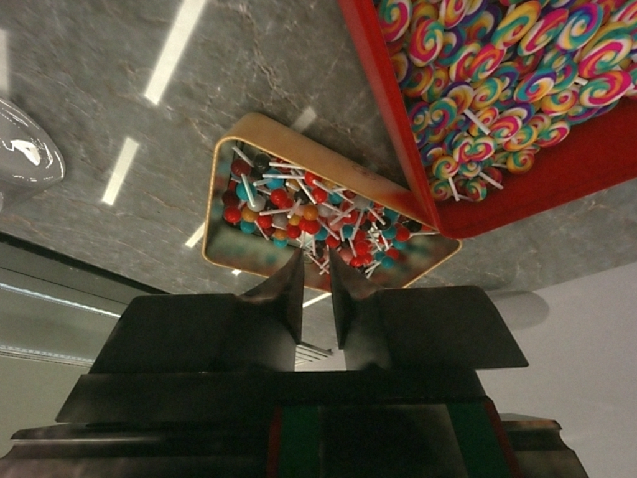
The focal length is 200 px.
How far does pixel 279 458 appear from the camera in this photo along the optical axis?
0.90 inches

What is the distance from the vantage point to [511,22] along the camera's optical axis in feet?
0.295

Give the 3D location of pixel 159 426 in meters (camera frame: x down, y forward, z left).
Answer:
(0.029, 0.030, 0.024)

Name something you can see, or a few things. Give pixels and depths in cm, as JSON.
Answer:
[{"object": "swirl lollipop", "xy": [591, 65], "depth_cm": 10.8}]

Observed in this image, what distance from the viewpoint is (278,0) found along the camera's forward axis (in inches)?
4.01

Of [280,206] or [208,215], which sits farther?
[280,206]

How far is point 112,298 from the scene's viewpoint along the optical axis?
30.8cm

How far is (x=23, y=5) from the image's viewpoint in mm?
102

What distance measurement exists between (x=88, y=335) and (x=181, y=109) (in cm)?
54.7

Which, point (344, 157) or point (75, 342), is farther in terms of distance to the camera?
point (75, 342)

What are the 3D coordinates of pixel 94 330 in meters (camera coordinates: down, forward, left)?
(0.181, 0.387, 0.442)

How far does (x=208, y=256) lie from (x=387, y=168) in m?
0.170

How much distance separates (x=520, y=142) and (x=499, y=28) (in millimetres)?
76

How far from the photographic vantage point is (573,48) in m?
0.100

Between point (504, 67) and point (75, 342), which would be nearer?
point (504, 67)

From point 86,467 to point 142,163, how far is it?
7.76 inches

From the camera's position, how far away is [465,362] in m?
0.029

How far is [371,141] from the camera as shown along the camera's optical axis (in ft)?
0.495
